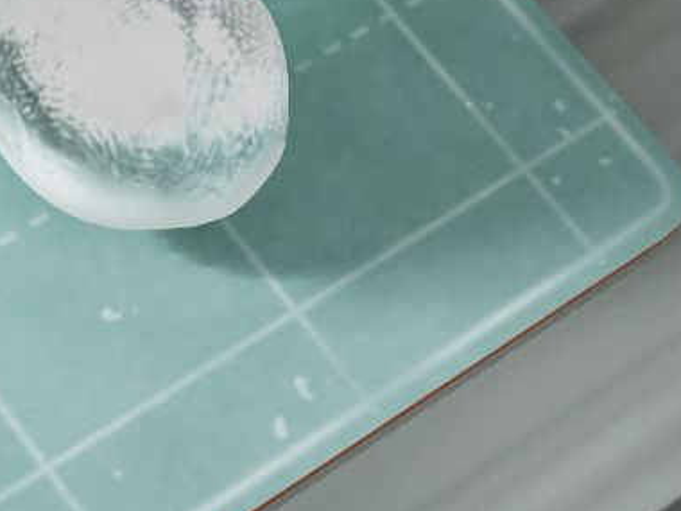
### camera to point 554,38 distance pls
(in cm) No need to be exact. Use a full sentence.
From the lens, point 554,38 is about 45 cm away.

### What is the depth value of point 151,409 (cm)? No need to be exact. Use a full sentence.
As far as I can tell, point 151,409 is 40 cm from the camera.

### Distance of point 466,307 from the lens (cm)? No need to be exact. Use a full sentence.
In camera coordinates, point 466,307 has a depth of 42 cm.

### does the camera sit more than 17 cm from point 194,198
True or false?
True

### What's the camera depth reading for point 409,167 (cm)? No need to be exact. Use a full sentence.
In camera coordinates, point 409,167 has a depth of 43 cm.

### Range to point 242,504 (cm)? No need to be exact. Use a full sentence.
From the viewpoint of this photo, point 242,504 is 40 cm away.

